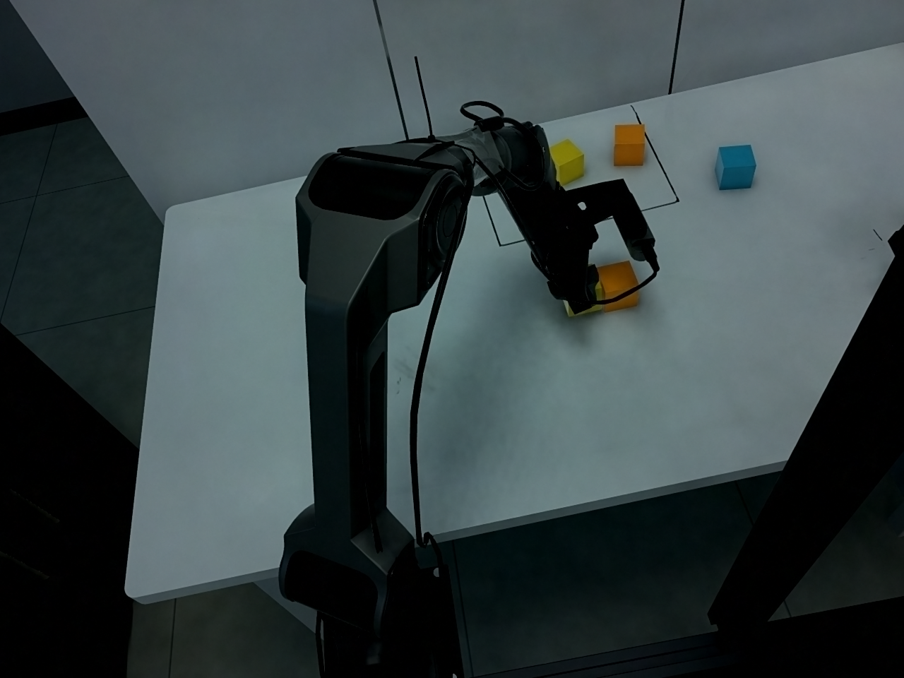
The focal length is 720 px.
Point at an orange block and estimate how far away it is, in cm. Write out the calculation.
Pixel: (633, 152)
Edge pixels: (629, 124), (629, 165)
Apparent span = 165 - 124 = 41 px
True span ≈ 5.6 cm
Depth = focal length * true span / apparent span = 720 * 5.6 / 41 = 98.3 cm
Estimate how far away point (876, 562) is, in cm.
137.3
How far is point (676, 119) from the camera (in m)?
1.058
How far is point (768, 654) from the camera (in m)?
0.642
